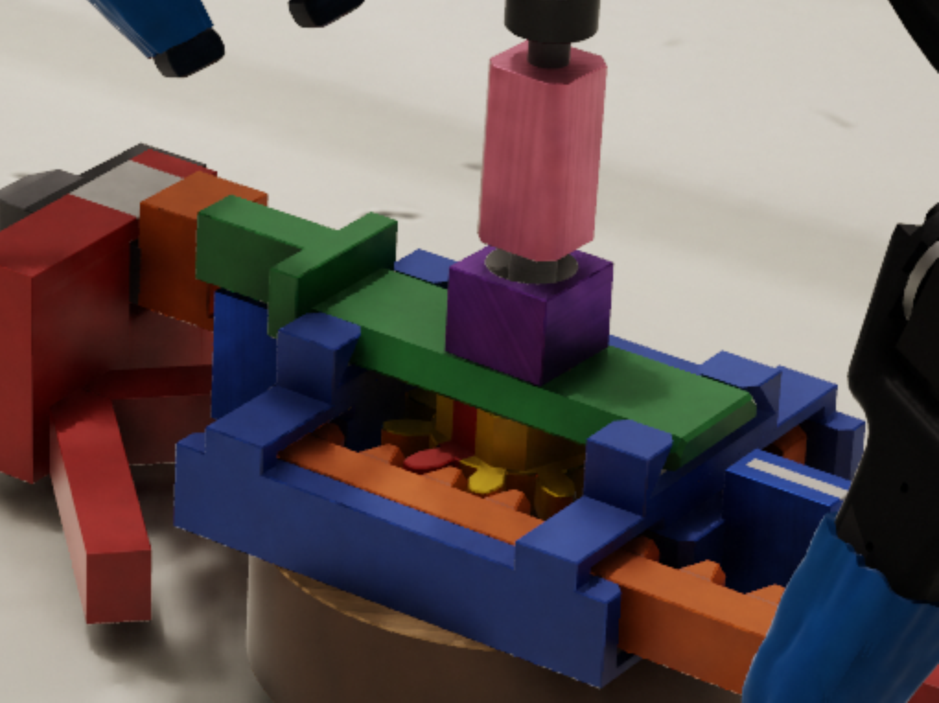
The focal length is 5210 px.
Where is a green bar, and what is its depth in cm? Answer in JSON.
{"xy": [293, 253], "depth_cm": 89.3}
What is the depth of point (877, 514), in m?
0.697
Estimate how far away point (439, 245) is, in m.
1.046
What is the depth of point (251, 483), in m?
0.866
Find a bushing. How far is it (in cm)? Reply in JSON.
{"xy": [542, 339], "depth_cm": 85.9}
